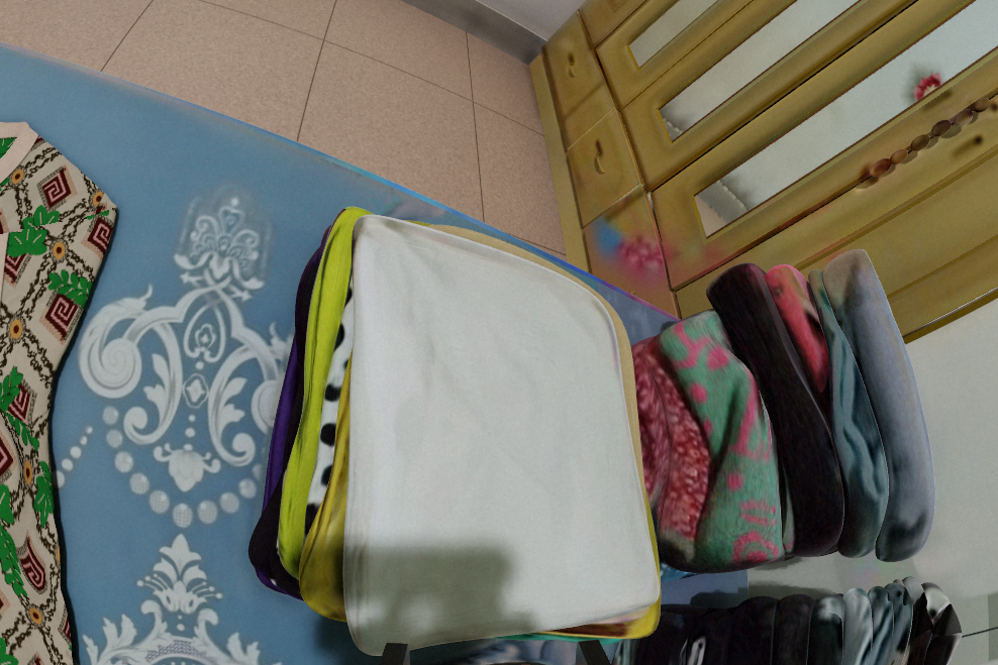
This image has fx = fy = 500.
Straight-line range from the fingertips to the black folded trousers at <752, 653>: 42.9 cm.
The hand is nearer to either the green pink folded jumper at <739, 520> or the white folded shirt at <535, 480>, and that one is the white folded shirt.
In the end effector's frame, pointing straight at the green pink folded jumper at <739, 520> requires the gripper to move down.
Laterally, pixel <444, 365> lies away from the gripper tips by 2.6 cm left.
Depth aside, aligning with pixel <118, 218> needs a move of 31.5 cm left and 21.5 cm up.
